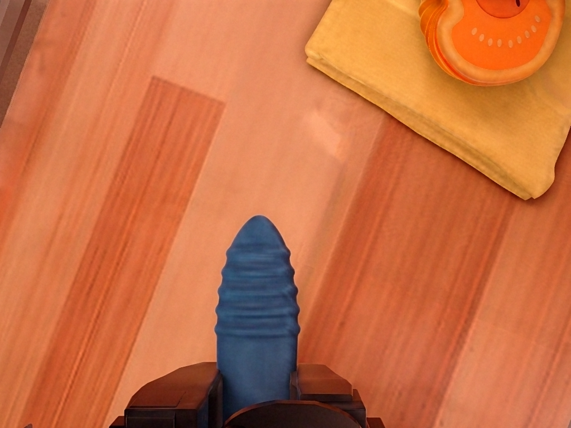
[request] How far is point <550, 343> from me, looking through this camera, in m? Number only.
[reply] 0.24
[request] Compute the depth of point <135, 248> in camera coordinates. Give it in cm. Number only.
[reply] 24
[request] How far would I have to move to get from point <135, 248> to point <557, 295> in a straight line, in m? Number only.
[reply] 0.16
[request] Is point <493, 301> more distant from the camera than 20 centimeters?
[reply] Yep.
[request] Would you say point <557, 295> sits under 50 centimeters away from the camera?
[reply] Yep.
